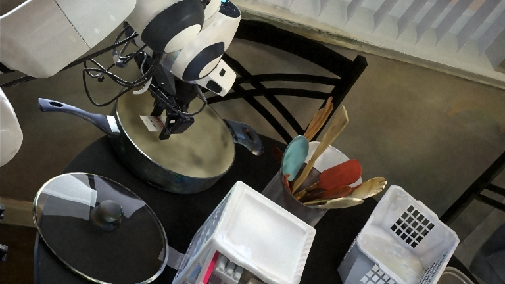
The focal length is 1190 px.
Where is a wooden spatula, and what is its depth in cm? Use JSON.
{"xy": [325, 144], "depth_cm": 241.0}
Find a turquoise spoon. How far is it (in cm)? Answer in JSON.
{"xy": [291, 158], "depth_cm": 231.0}
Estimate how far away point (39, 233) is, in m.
2.125
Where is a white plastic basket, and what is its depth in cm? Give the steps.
Pixel: (365, 264)
Opposite edges: (361, 228), (439, 278)
Apparent size = sqrt((439 - 361)^2 + (278 - 228)^2) = 93 px
Actual size: about 19.6 cm
Distance from the camera = focal length * actual size / apparent size = 1190 * 19.6 / 93 = 250.8 cm
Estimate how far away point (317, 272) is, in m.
2.464
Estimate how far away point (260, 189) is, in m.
2.556
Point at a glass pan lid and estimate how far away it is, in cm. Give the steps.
Pixel: (114, 252)
Opposite edges: (38, 189), (162, 271)
Apparent size = sqrt((162 - 38)^2 + (271 - 189)^2) = 149 px
Actual size: about 27.4 cm
Distance from the camera = focal length * actual size / apparent size = 1190 * 27.4 / 149 = 218.8 cm
